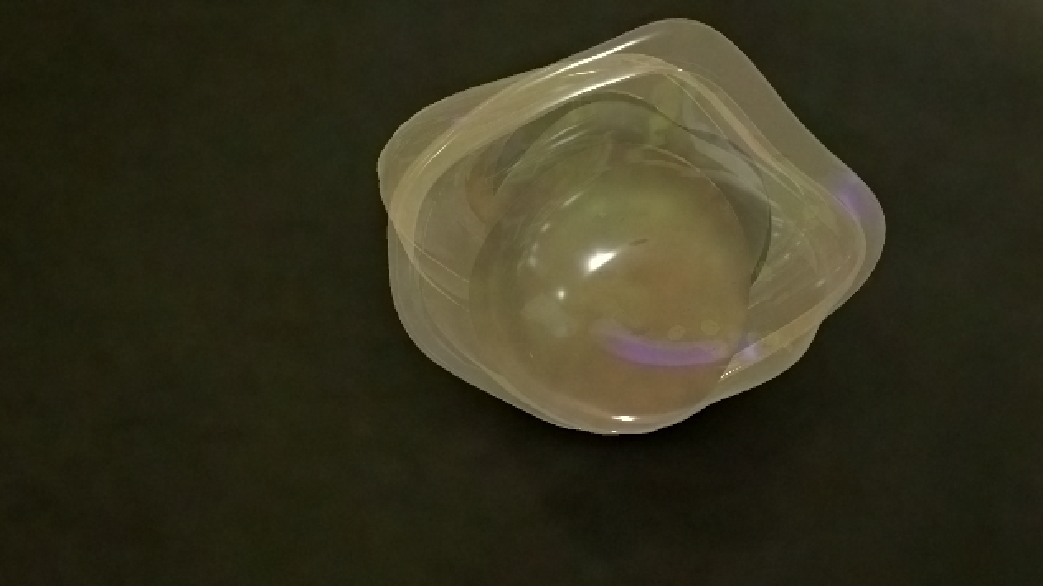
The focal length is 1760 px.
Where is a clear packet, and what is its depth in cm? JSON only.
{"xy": [632, 184], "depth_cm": 15.0}
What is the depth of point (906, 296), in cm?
18.5
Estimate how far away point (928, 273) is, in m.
0.186
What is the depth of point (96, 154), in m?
0.184
